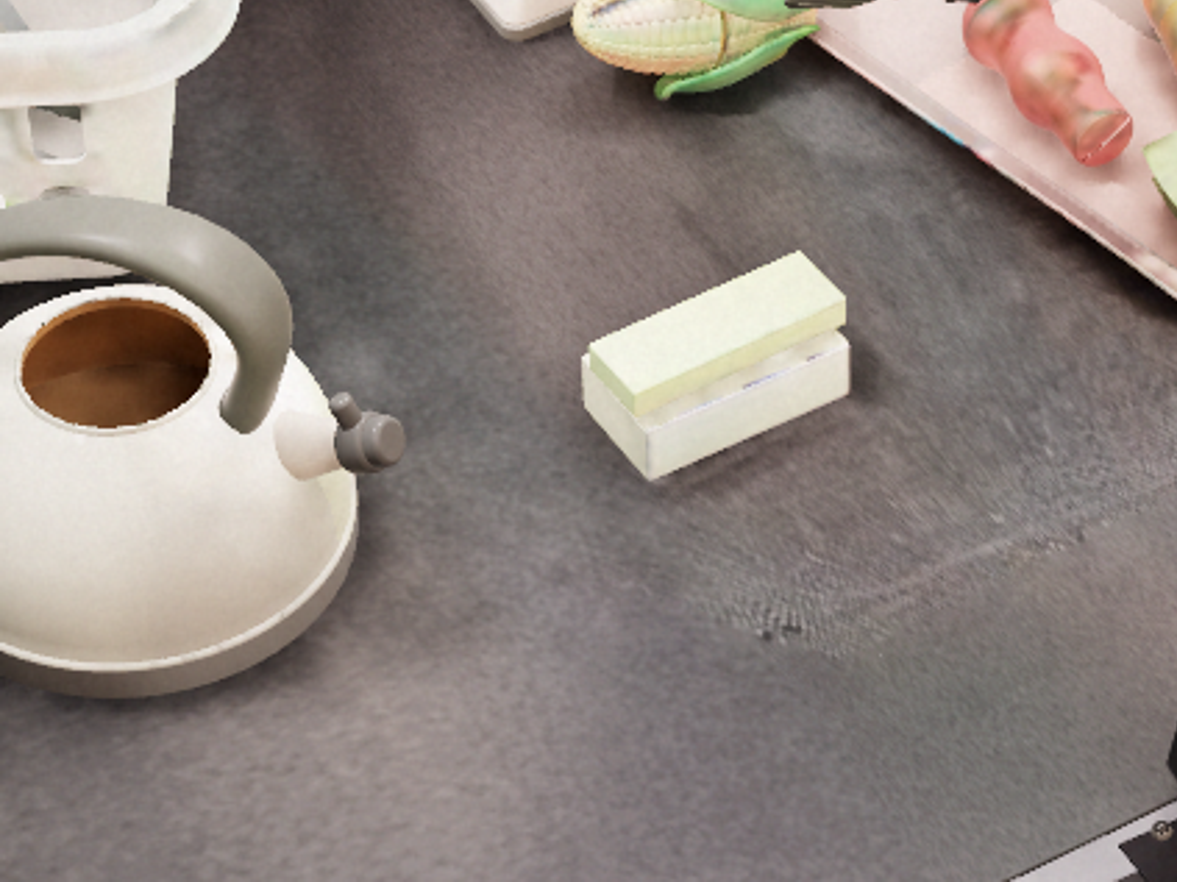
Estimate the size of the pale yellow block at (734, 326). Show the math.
Actual size: about 7.3 cm
Endpoints: (603, 384), (830, 284)
Size in the image = sqrt((830 - 603)^2 + (384 - 284)^2) = 248 px
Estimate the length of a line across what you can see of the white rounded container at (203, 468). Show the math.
Actual size: about 13.2 cm
Endpoints: (203, 217), (203, 684)
Size in the image = 684 - 217 = 467 px
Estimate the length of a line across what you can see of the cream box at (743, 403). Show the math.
Actual size: about 7.4 cm
Endpoints: (596, 419), (848, 393)
Size in the image = sqrt((848 - 596)^2 + (419 - 393)^2) = 253 px
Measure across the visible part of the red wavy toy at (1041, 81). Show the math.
Actual size: about 2.8 cm
Endpoints: (1016, 102), (1086, 44)
Size in the image = sqrt((1086 - 1016)^2 + (102 - 44)^2) = 91 px
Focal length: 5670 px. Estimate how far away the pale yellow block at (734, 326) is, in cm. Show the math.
Distance = focal length * actual size / size in the image = 5670 * 7.3 / 248 = 166.9 cm
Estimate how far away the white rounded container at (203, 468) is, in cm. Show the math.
Distance = focal length * actual size / size in the image = 5670 * 13.2 / 467 = 160.3 cm
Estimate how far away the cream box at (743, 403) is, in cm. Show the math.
Distance = focal length * actual size / size in the image = 5670 * 7.4 / 253 = 165.8 cm
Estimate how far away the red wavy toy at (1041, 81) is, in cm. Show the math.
Distance = focal length * actual size / size in the image = 5670 * 2.8 / 91 = 174.5 cm
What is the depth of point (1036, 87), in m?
1.71
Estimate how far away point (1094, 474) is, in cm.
161.8
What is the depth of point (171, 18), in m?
1.60
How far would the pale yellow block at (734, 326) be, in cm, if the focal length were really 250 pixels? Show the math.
Distance = focal length * actual size / size in the image = 250 * 7.3 / 248 = 7.4 cm
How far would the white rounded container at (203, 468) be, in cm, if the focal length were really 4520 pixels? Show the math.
Distance = focal length * actual size / size in the image = 4520 * 13.2 / 467 = 127.8 cm
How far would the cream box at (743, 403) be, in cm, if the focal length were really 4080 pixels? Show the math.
Distance = focal length * actual size / size in the image = 4080 * 7.4 / 253 = 119.3 cm
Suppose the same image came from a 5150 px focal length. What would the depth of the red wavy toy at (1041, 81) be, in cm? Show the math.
Distance = focal length * actual size / size in the image = 5150 * 2.8 / 91 = 158.5 cm
